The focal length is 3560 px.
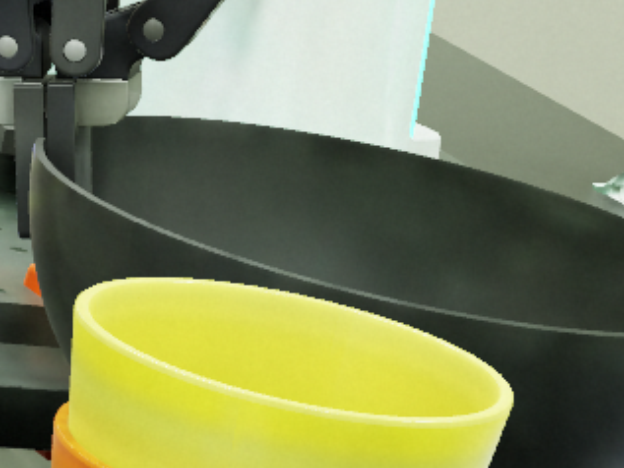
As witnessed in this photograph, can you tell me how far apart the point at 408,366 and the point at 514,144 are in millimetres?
901

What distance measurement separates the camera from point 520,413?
0.76 metres

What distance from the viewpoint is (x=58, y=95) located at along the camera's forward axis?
32.53 inches

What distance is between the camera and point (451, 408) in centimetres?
63.8

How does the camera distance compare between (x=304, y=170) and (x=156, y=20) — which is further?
(x=304, y=170)

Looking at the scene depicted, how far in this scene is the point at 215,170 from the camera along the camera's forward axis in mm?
898

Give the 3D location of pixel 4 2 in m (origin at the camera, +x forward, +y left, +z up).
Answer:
(0.823, 0.071, 0.053)

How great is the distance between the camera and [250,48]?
1177mm

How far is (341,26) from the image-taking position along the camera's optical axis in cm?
119.2

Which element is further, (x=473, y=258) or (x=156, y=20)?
(x=473, y=258)

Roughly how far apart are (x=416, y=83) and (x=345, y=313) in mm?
601

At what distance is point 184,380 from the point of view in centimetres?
58.3

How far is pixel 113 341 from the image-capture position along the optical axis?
59.3cm

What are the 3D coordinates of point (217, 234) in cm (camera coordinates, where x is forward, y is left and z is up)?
(89.9, 2.4, 0.0)

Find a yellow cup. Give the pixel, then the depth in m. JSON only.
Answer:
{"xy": [166, 400], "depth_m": 0.585}

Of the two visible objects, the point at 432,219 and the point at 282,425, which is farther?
the point at 432,219

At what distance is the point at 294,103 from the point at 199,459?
23.81 inches

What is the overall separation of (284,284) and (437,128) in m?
0.79
